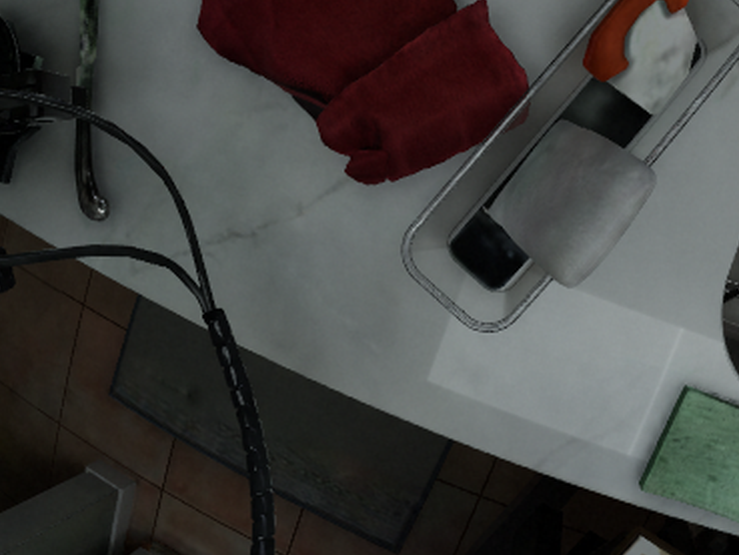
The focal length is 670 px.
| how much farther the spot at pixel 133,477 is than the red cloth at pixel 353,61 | 1.23 meters |
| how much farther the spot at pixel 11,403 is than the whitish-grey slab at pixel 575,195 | 1.41 meters |
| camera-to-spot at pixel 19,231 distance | 1.64 meters |
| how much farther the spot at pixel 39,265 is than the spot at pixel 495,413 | 1.22 meters |
